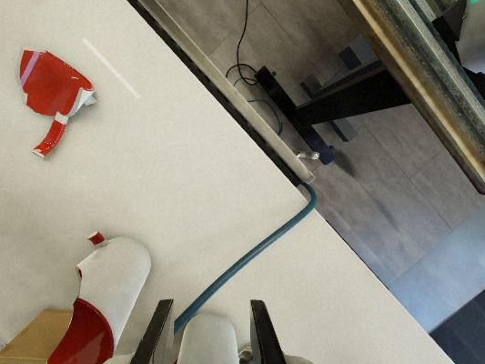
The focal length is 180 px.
(1) For a student exercise: find the displacement, in the gripper frame, from the fingertips to pixel (97, 99).
Solution: Left: 15.5 cm; up: 16.9 cm; forward: 13.8 cm.
(2) Is 23 cm more than the distance from the fingertips to the blue cord seen at (220, 283)? (yes/no)
Solution: Yes.
(3) Tell the distance of the fingers tips to the large red mug shard seen at (64, 90).
Solution: Around 29.2 cm.
(4) How far is the small red curved strip seen at (54, 141) laterally from where the fingertips are?
Solution: Left: 20.8 cm.
(5) Tell me whether the broken white red mug seen at (89, 343) or pixel (35, 342) is closer to the end effector's fingertips.
Solution: The broken white red mug seen at (89, 343).
